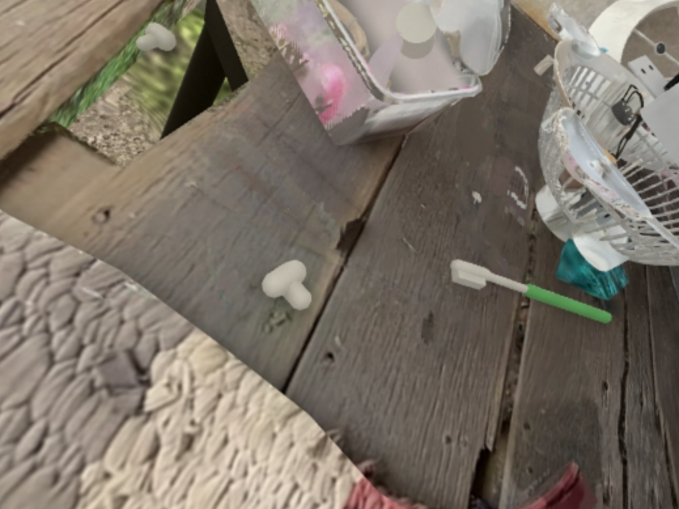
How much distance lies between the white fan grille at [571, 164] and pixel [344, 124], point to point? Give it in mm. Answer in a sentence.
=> I get 145 mm.
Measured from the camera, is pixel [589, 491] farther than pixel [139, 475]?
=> Yep.
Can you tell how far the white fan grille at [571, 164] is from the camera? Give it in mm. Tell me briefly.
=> 278 mm or so.
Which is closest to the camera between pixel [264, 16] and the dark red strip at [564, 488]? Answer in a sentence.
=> The dark red strip at [564, 488] is closer.
